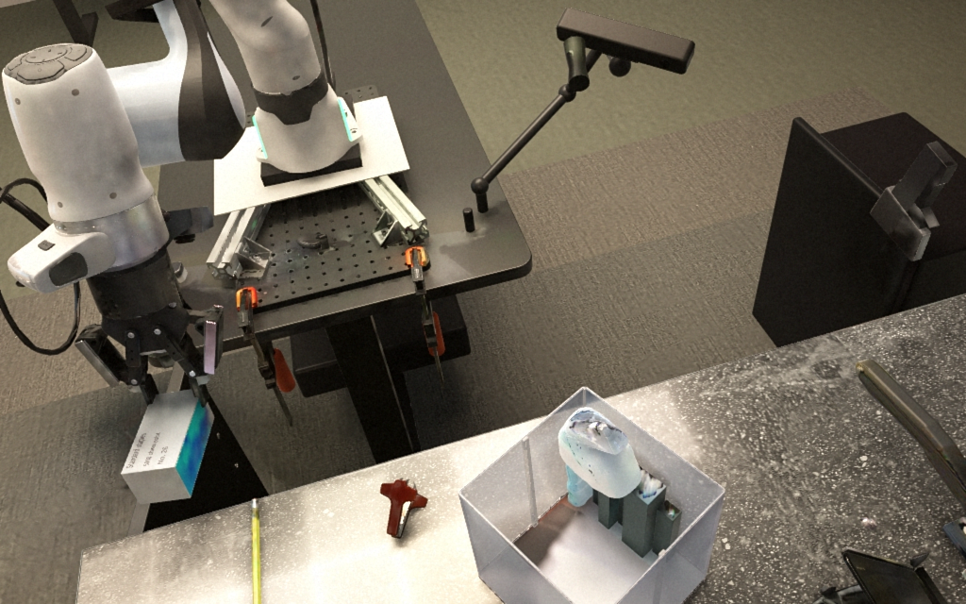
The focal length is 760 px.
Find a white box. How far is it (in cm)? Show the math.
Position in the image: (174, 454)
Edge pixels: (150, 502), (184, 389)
Apparent size = sqrt((184 - 150)**2 + (502 - 389)**2) = 118 px
Real size ~ 11.8 cm
Distance from the camera = focal length * real size / apparent size = 760 * 11.8 / 118 = 76.0 cm
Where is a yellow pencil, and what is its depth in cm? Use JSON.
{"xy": [254, 502], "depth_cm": 79.0}
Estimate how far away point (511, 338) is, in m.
2.072
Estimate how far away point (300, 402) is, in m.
1.993
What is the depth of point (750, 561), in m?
0.699
